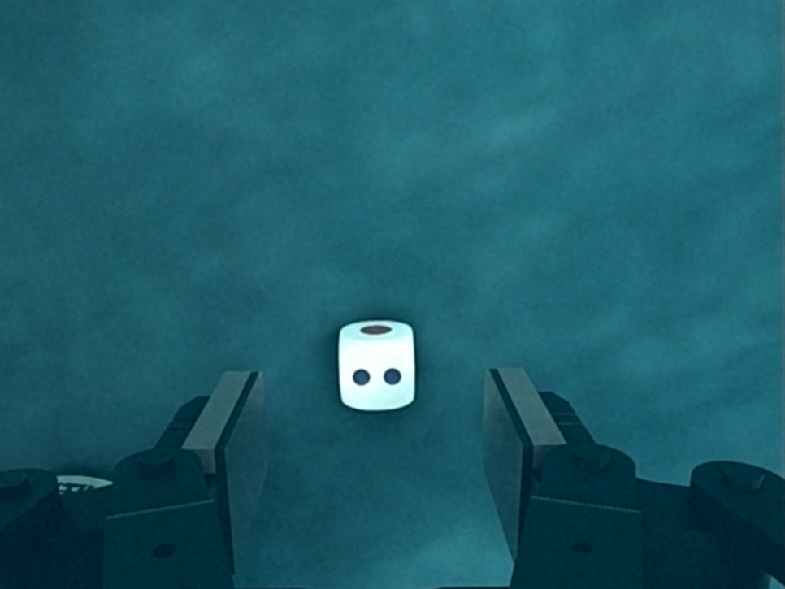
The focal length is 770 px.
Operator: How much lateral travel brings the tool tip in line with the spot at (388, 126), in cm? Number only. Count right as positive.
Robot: 0.3
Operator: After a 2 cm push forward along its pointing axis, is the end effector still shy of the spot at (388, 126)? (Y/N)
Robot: Y.
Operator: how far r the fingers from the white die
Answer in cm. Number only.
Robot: 2.9
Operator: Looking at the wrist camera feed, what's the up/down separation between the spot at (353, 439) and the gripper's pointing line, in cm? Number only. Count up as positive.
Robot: -2.5
